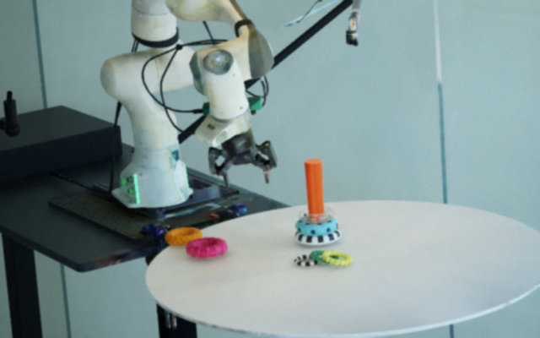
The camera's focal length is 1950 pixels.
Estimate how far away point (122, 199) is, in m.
4.941
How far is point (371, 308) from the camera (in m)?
4.079
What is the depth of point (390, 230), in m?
4.572
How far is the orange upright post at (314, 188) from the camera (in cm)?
458.6
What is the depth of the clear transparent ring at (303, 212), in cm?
451.3
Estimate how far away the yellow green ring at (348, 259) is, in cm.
435.5
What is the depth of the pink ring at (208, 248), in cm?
445.7
